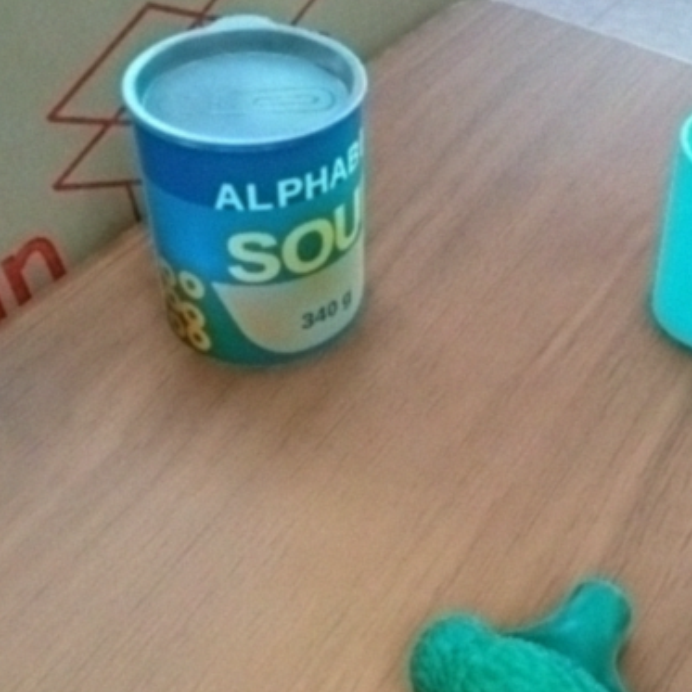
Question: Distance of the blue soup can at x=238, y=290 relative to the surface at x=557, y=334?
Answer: About 10 cm

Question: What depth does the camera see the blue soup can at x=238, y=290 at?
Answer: About 28 cm

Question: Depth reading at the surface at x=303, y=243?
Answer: About 27 cm

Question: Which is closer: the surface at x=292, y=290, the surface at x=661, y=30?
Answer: The surface at x=292, y=290

